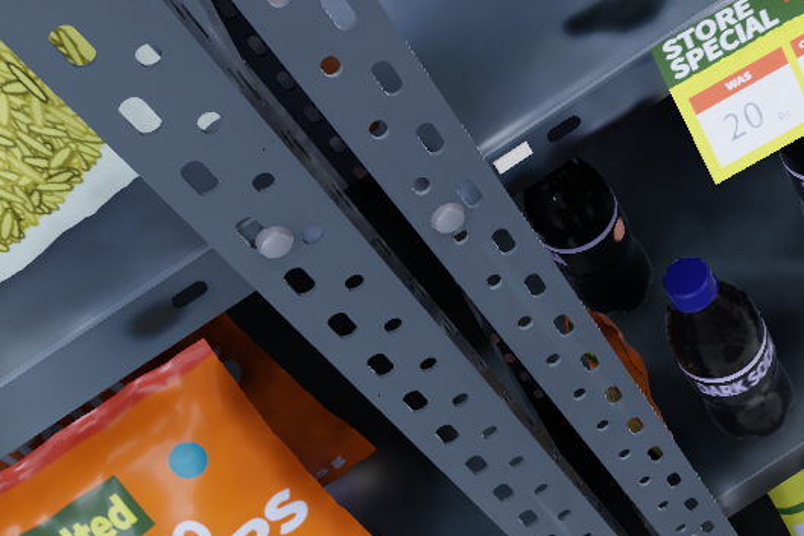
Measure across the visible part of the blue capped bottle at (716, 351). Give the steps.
Real size ≈ 5.4 cm
Opposite edges: (682, 368), (765, 327)
Size in the image = √((765 − 682)² + (368 − 327)²) = 93 px
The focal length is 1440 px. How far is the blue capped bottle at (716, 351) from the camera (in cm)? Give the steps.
Distance = focal length × real size ÷ size in the image = 1440 × 5.4 ÷ 93 = 83.6 cm
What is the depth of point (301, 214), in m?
0.573
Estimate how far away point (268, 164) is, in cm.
54.6
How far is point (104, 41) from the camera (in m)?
0.476
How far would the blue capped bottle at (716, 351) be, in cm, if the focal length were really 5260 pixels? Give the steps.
Distance = focal length × real size ÷ size in the image = 5260 × 5.4 ÷ 93 = 305.4 cm
